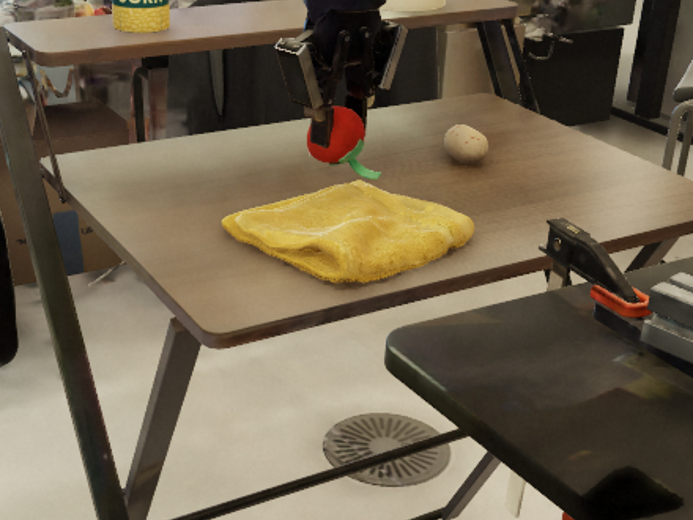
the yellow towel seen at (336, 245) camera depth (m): 0.96
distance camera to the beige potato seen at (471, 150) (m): 1.25
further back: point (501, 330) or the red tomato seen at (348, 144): red tomato seen at (348, 144)
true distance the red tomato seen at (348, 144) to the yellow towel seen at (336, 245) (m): 0.11
